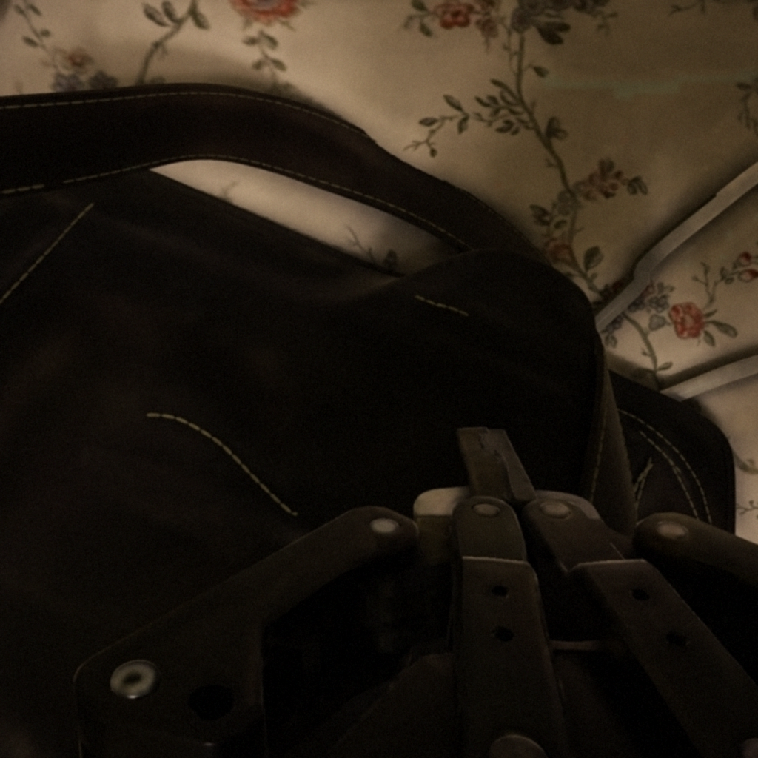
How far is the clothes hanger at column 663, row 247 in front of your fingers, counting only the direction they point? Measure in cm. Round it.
Approximately 13 cm.
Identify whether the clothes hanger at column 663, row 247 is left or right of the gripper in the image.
Right, I think.
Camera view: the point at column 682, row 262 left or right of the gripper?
Easy: right.
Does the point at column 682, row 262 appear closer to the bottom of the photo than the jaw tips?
No.
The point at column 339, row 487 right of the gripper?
No.
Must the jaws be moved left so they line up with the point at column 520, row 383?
No.
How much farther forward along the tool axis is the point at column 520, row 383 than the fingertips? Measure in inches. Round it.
Approximately 2 in.
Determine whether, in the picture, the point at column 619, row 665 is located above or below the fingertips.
In the picture, the point at column 619, row 665 is below the fingertips.
